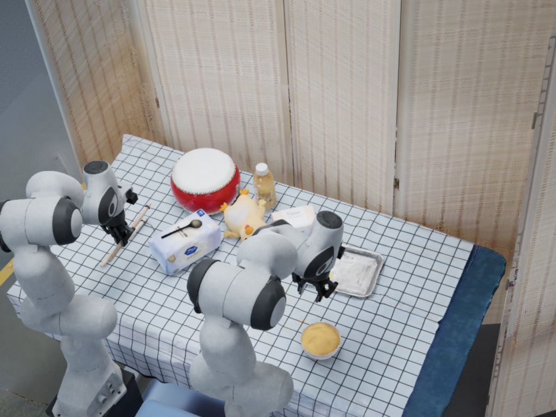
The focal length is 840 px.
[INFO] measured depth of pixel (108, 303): 216 centimetres
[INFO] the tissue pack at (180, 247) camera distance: 264 centimetres
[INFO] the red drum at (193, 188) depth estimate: 277 centimetres
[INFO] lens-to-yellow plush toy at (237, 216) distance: 271 centimetres
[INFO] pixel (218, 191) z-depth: 278 centimetres
